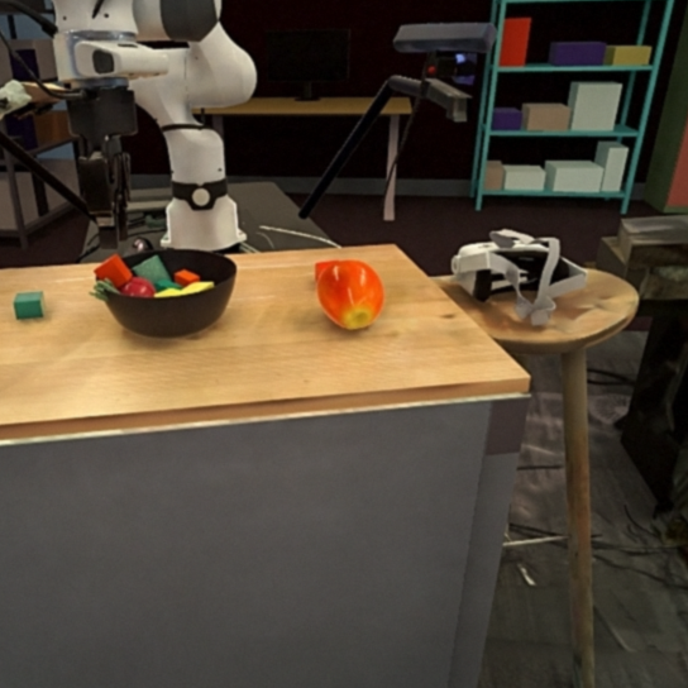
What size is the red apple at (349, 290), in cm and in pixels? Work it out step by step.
Actual span ≈ 8.4 cm
Endpoints: (335, 262), (366, 325)
Span in pixels = sqrt((366 - 335)^2 + (325 - 262)^2) = 70 px
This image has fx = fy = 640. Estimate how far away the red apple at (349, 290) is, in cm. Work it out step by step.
Depth = focal length * actual span / span in pixels = 640 * 8.4 / 70 = 76.8 cm
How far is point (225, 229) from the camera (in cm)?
134.9
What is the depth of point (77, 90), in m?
0.68
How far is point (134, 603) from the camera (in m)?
0.72
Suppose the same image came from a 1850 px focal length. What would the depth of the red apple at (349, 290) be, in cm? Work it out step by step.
Depth = focal length * actual span / span in pixels = 1850 * 8.4 / 70 = 222.0 cm
